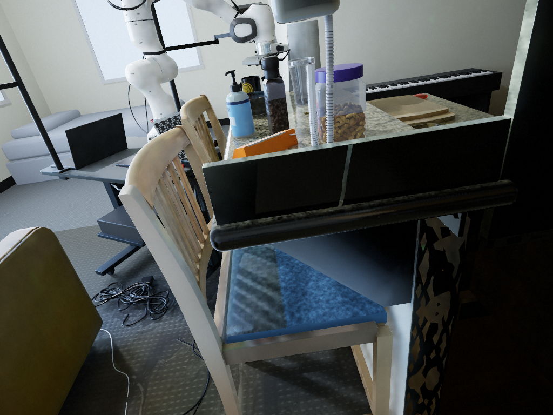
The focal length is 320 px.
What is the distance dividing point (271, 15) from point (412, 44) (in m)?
1.958

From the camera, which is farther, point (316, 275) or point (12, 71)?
point (12, 71)

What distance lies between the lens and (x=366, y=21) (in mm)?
2588

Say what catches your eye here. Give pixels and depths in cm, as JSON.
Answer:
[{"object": "black pepper mill", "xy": [277, 99], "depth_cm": 88.7}, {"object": "blue lotion pump bottle", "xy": [238, 125], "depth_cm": 92.5}, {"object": "wooden chair", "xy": [250, 315], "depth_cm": 79.3}]

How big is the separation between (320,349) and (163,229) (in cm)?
45.2

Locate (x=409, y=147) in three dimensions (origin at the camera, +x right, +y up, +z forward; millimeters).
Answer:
(199, 89, 482)

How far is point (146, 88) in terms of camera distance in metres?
1.371

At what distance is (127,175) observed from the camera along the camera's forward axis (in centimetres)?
59.0

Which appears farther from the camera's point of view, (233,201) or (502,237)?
(502,237)

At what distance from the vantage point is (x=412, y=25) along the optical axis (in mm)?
2627

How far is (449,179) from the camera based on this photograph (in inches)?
20.16

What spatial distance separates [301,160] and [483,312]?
4.565ft

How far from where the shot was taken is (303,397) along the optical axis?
123.0cm

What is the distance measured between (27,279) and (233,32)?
1.198 m

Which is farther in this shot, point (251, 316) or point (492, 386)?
point (492, 386)

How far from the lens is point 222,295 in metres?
0.854

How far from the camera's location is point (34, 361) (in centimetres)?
113.7

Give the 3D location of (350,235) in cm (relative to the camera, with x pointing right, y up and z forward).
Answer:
(12.7, -4.8, 55.7)
